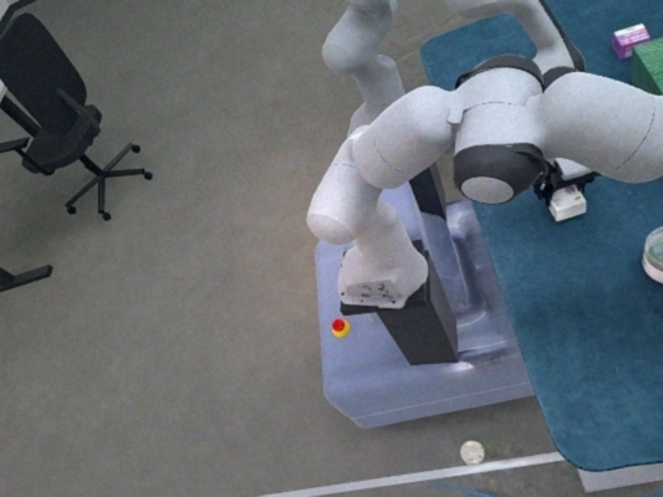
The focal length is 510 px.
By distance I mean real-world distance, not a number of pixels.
What's the as-the-crow-flies distance from point (503, 188) to point (454, 318)? No need to be exact. Spell it out.
=> ninety-three centimetres
Determine whether point (452, 362) is located at a distance greater than 60 centimetres from the camera. Yes or no?
=> yes
Say which is more distant from the camera: point (338, 67) or point (503, 188).
=> point (338, 67)
Which is the more faraway one, point (570, 191) or point (570, 129)?
=> point (570, 191)
Which one is deeper in the image, point (335, 37) or point (454, 318)?
=> point (454, 318)
